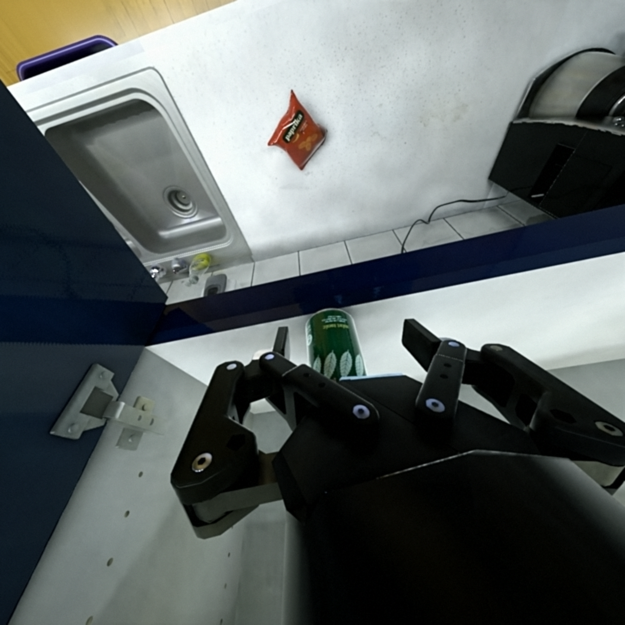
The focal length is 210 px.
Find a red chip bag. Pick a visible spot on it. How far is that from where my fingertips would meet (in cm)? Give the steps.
Where the fingertips would meet: at (343, 327), depth: about 17.2 cm
Red chip bag: at (298, 140), depth: about 58.5 cm
Ahead = object depth - fingertip depth = 58.5 - 17.2 = 41.3 cm
Right of the fingertips: about -6.4 cm
Down from the fingertips: about -48.5 cm
Total distance = sqrt(ahead^2 + right^2 + down^2) = sqrt(41.3^2 + (-6.4)^2 + (-48.5)^2) = 64.0 cm
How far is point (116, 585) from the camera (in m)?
0.196
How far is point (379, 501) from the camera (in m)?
0.037
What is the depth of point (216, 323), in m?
0.268
